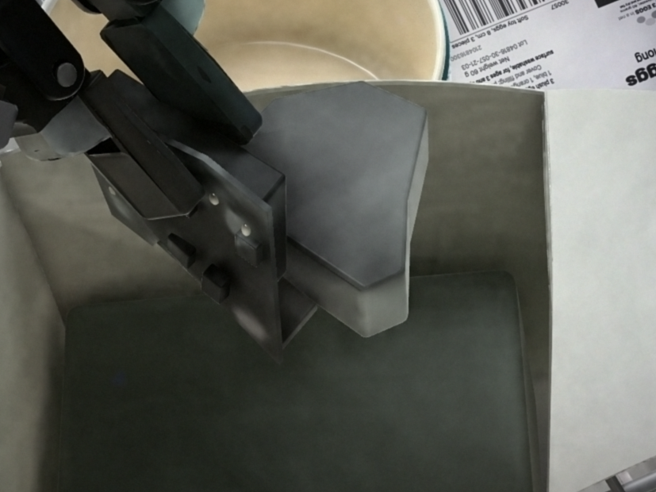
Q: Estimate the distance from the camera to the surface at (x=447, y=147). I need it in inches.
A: 32.4
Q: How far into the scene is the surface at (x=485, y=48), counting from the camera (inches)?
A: 37.9
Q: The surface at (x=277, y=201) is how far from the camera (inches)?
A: 27.7
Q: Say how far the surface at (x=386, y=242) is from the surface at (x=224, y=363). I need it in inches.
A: 4.9
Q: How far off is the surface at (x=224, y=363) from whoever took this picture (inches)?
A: 32.9
